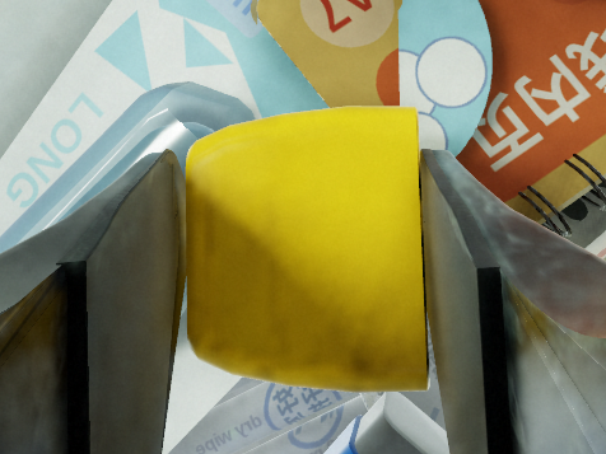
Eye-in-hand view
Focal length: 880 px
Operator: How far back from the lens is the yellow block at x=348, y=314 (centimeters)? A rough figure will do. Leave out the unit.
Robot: 14
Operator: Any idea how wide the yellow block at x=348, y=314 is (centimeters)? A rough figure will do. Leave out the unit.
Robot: 4
